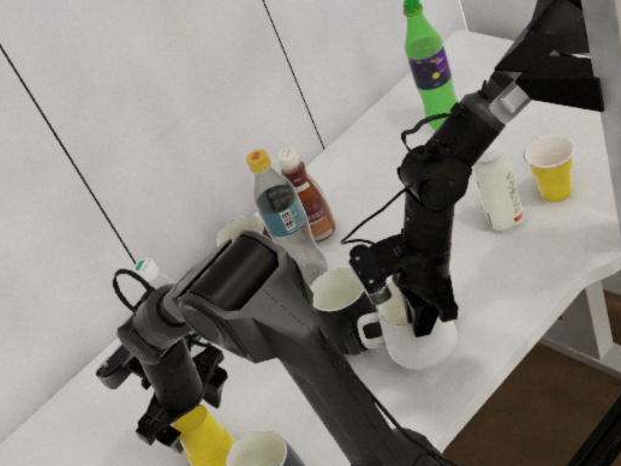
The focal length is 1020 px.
Find the distance between the spot at pixel (22, 376) and the camera. Reply in plain English. Somewhere near 4.9 feet.
Answer this for the image: the spot at pixel (350, 395) closer to the camera than the green soda bottle at (427, 82)? Answer yes or no. Yes
Are the camera and the white milk bottle at (499, 211) separated by more than 3.2 feet? Answer yes or no. Yes
Judging from the image, how far is the green soda bottle at (427, 82) from the white milk bottle at (499, 211)? Reply in plain English. Roughly 0.9 feet.
From where the camera stands, is the spot at pixel (503, 461) or the spot at pixel (95, 135) closer? Reply in plain English. The spot at pixel (95, 135), I think.
